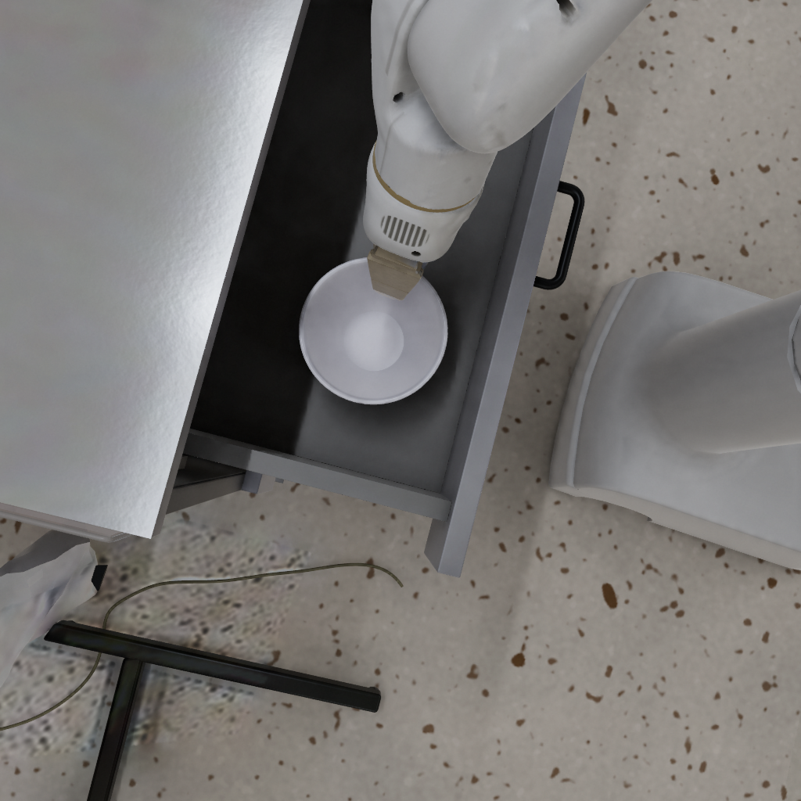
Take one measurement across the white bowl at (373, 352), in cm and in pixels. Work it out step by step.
True size ≈ 12.9 cm
Edge pixels: (302, 310), (442, 357)
Size in the image = √((442 − 302)² + (357 − 310)²) = 148 px
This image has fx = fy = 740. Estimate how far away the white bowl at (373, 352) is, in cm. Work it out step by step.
Depth = focal length × true size ÷ size in the image = 740 × 12.9 ÷ 148 = 64.5 cm
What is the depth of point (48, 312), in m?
0.478
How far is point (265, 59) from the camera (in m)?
0.494
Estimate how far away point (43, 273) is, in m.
0.479
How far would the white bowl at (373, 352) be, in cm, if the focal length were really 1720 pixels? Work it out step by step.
Depth = focal length × true size ÷ size in the image = 1720 × 12.9 ÷ 148 = 149.9 cm
